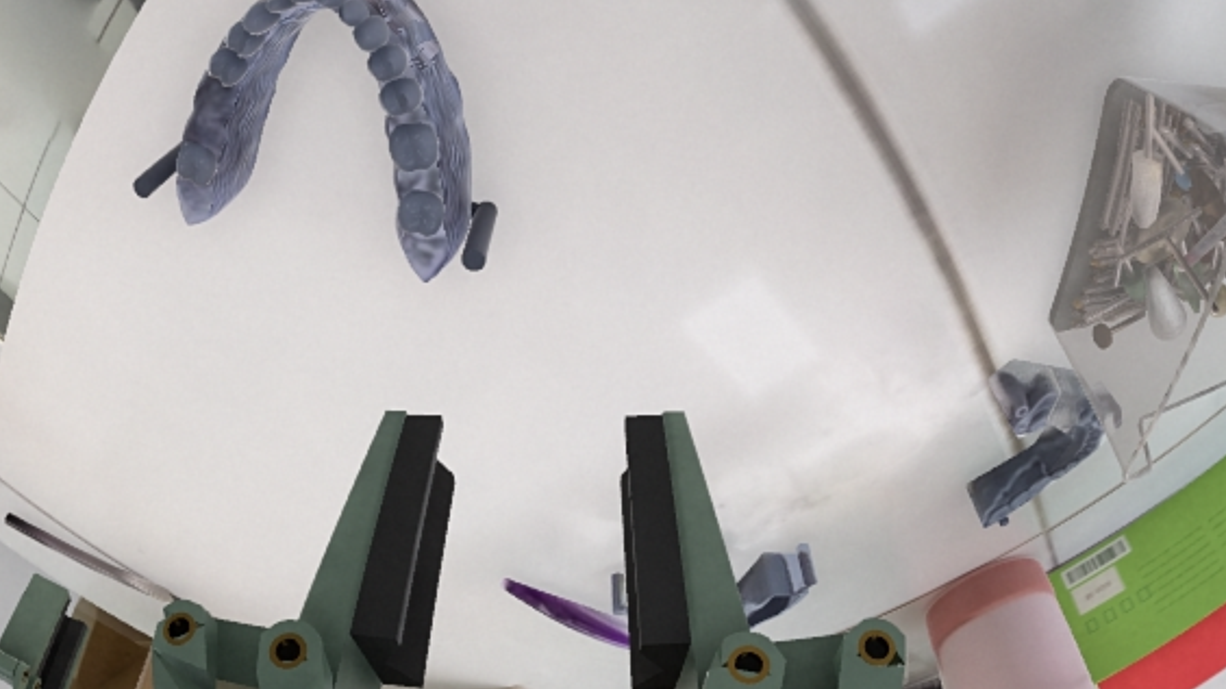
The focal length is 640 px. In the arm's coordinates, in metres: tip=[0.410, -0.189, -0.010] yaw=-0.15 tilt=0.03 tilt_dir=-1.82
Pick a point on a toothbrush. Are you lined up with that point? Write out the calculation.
Toothbrush: at (609, 627)
Going straight down, the gripper lands at: (544, 316)
Offset right in the image: about 0.023 m
Offset up in the image: about -0.166 m
Image right, in the arm's axes = (cos(yaw), sin(yaw)) = (cos(-0.15), sin(-0.15)) = (0.989, -0.149)
Image up, in the arm's axes = (-sin(yaw), cos(yaw)) = (0.149, 0.989)
Move = offset right * image right + offset up * image up = 0.023 * (0.989, -0.149) + (-0.166) * (0.149, 0.989) = (-0.002, -0.168) m
Target = tip + move = (0.410, -0.189) + (-0.002, -0.168) = (0.408, -0.357) m
Length of the move = sqrt((-0.002)^2 + (-0.168)^2) = 0.168 m
Lined up (within 0.02 m)? 0.168 >= 0.02, so no
